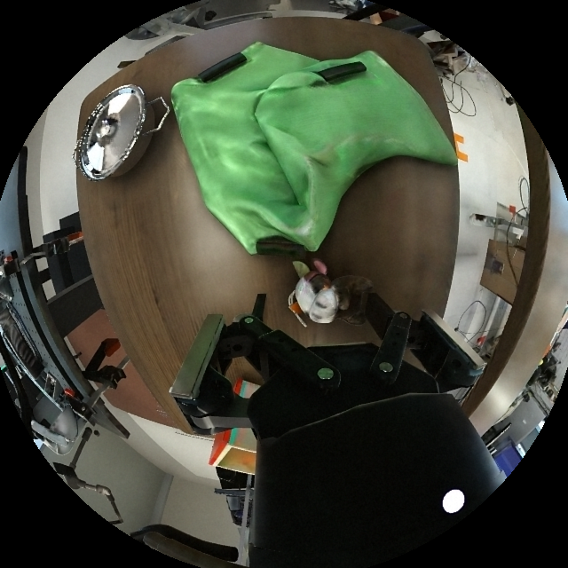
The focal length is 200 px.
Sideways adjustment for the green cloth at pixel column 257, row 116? Left 4.8 cm
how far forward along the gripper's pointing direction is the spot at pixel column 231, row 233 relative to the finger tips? 1.6 cm
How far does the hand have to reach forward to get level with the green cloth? 0.6 cm
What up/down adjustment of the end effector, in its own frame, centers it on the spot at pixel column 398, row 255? Up 3.6 cm
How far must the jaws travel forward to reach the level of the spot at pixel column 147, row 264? 2.4 cm
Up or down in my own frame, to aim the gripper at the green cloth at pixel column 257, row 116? Up
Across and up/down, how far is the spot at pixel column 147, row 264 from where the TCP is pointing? Left 17.1 cm, up 2.6 cm
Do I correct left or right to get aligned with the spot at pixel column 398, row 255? Right
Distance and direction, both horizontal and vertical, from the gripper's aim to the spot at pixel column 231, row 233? Left 7.2 cm, up 5.2 cm
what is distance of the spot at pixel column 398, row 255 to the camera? 17.3 cm
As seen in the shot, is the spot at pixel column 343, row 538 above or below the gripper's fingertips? Below
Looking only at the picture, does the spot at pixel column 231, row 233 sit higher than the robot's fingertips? Yes
